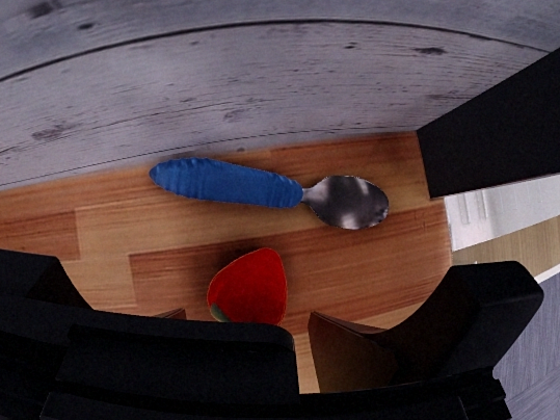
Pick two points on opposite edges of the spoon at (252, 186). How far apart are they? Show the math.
Physical span ≈ 13.8 cm
Endpoints: (149, 169), (388, 209)
Span in the image = √((388 − 149)² + (209 − 169)²) = 242 px
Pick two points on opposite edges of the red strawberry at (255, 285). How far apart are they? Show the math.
Physical span ≈ 3.8 cm
Endpoints: (210, 282), (286, 287)
Span in the image = √((286 − 210)² + (287 − 282)²) = 76 px
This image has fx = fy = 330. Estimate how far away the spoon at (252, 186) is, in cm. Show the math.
Distance = focal length × physical span ÷ span in the image = 330 × 13.8 ÷ 242 = 18.8 cm
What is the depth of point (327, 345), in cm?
11.9
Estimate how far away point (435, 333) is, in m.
0.053
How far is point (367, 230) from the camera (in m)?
0.191
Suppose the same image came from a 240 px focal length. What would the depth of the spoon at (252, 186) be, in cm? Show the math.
Distance = focal length × physical span ÷ span in the image = 240 × 13.8 ÷ 242 = 13.7 cm
